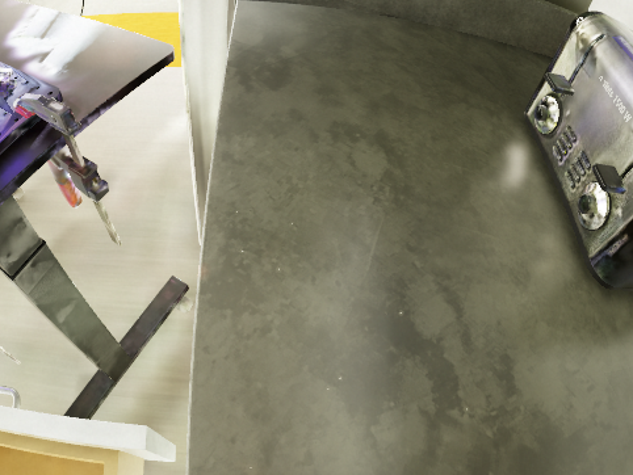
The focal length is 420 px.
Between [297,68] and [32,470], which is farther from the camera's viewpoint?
[297,68]

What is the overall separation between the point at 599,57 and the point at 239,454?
0.493 meters

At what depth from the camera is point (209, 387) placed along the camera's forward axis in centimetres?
26.3

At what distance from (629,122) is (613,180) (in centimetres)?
5.9

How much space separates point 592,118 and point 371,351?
0.336 m

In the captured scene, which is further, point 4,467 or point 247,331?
point 4,467

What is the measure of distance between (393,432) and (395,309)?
96mm

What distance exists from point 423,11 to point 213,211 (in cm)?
50.4

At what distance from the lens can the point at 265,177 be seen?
373 millimetres

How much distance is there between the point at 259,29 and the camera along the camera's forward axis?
522mm

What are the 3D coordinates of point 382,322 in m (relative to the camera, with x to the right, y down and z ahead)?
(0.051, 0.064, 0.313)

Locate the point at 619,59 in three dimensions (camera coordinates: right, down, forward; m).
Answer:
(0.312, -0.179, 0.327)

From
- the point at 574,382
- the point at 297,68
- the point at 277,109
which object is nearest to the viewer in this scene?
the point at 574,382

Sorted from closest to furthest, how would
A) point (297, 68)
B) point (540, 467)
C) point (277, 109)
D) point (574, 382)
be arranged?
point (540, 467)
point (574, 382)
point (277, 109)
point (297, 68)

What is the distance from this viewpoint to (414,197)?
0.390m

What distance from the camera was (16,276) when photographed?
478 mm

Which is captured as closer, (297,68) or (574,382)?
(574,382)

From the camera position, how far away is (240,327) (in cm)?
29.2

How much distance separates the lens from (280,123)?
1.366 ft

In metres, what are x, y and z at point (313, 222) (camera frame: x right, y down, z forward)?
(-0.003, -0.013, 0.354)

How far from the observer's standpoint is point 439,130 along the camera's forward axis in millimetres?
456

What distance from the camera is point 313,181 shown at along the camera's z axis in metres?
0.379

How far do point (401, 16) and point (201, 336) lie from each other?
0.582 meters
